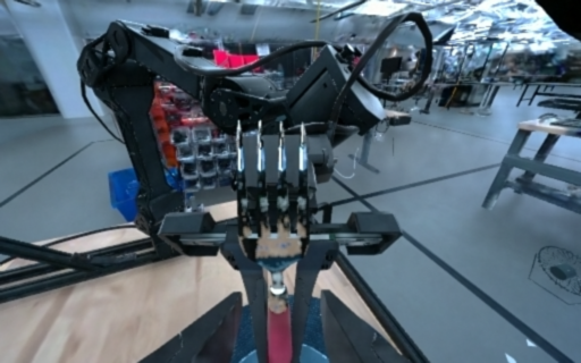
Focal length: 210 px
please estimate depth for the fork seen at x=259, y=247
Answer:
76 millimetres
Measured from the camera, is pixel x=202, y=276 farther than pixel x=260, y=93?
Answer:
yes
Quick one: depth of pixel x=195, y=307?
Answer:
392 millimetres
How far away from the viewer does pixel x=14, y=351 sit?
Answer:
333 millimetres
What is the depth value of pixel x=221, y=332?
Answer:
73 millimetres
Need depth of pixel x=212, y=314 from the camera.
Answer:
77 millimetres
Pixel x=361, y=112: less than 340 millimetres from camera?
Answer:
yes
